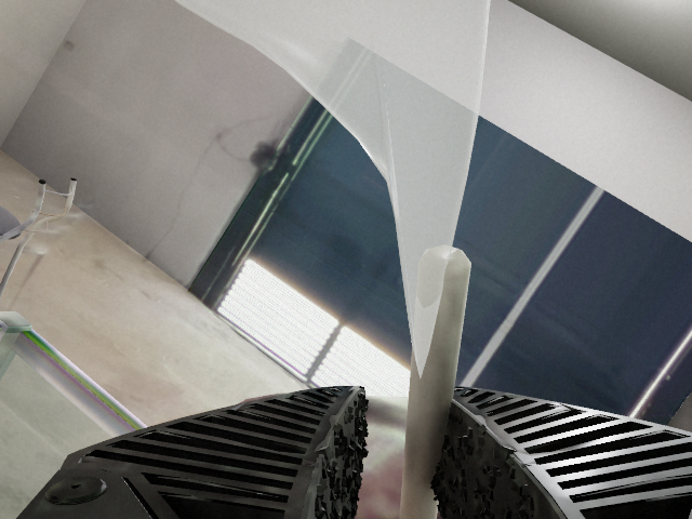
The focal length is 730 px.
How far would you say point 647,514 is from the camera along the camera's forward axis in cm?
6.4

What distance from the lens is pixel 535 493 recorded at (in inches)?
2.66

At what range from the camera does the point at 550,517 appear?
2.50 inches

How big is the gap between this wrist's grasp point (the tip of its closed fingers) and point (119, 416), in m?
0.211

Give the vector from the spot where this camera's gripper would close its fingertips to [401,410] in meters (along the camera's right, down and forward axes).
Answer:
(0.005, 0.006, 0.043)

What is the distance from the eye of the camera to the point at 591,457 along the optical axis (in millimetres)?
74

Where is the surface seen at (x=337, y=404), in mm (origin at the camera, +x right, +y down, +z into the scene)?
(-1, 19, 95)

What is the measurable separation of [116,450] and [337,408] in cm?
2.9

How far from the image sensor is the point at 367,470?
13.2 centimetres

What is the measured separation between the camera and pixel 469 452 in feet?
0.294

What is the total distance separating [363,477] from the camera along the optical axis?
130 mm

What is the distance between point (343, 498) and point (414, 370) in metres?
0.018

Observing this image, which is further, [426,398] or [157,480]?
[426,398]

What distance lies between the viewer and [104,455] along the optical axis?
0.076 metres

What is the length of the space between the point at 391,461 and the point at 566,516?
0.250 feet

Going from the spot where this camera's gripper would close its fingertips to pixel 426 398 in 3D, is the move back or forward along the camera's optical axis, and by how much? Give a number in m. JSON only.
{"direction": "back", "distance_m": 0.022}

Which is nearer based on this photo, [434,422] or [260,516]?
[260,516]

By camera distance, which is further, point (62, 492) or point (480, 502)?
point (480, 502)

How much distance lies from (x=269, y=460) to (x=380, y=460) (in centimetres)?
6.5

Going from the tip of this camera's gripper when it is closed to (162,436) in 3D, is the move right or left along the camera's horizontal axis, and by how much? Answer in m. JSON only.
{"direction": "left", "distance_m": 0.028}

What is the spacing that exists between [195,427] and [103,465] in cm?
1.5

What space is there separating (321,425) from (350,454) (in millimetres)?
14

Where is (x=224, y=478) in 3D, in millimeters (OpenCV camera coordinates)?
(-12, 21, 71)

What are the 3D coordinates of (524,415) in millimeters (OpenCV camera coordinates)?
(23, 20, 93)

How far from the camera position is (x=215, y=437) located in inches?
3.18
